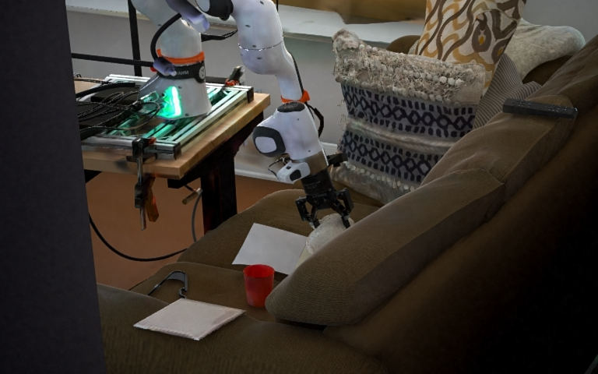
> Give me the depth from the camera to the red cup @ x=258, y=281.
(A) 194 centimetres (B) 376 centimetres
B
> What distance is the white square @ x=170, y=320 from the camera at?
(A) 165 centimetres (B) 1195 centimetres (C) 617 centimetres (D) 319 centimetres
D
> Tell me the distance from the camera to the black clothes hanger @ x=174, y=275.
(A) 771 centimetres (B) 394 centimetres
B
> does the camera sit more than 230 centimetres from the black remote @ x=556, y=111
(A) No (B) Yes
B
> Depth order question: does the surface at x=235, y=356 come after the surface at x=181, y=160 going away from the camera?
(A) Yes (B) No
B
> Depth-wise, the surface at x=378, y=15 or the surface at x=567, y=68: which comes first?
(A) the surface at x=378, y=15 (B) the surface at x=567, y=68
B
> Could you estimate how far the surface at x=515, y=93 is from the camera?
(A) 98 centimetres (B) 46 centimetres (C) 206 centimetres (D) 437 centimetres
D
